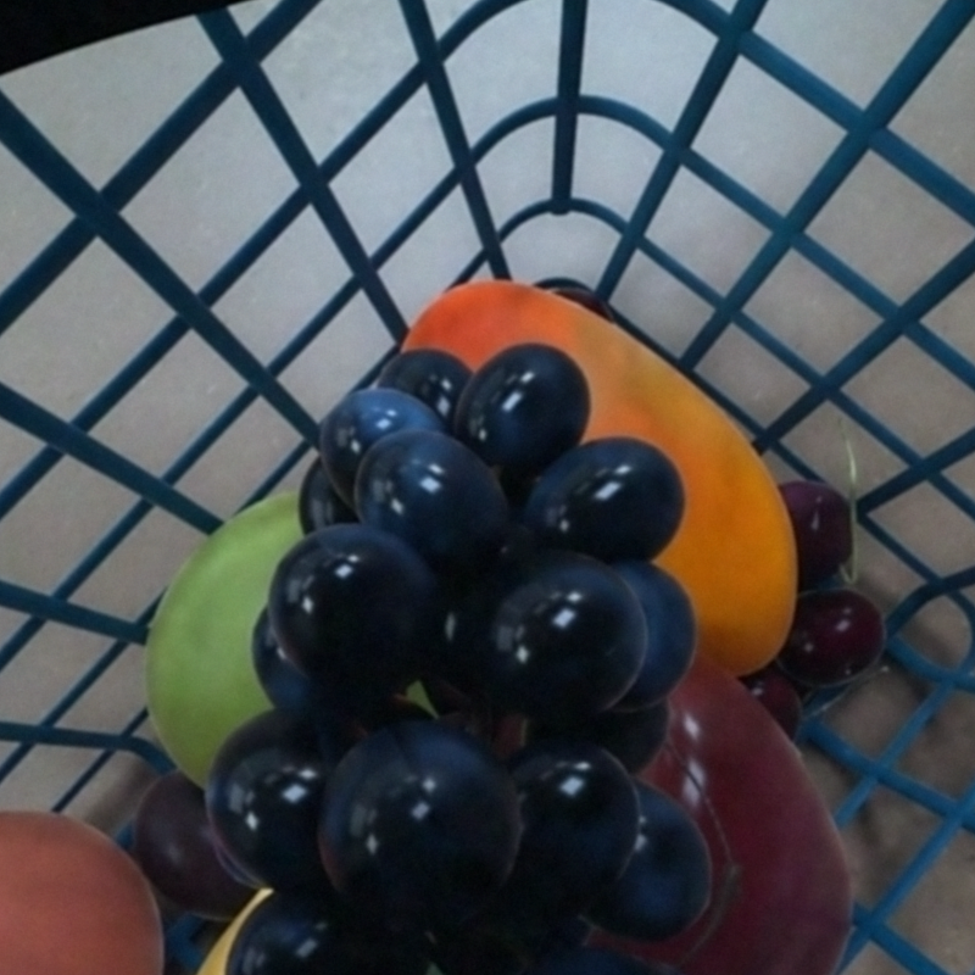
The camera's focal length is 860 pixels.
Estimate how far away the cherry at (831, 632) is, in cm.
20.5
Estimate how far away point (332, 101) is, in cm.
25.3
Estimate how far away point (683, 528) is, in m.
0.181
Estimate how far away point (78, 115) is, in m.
0.257
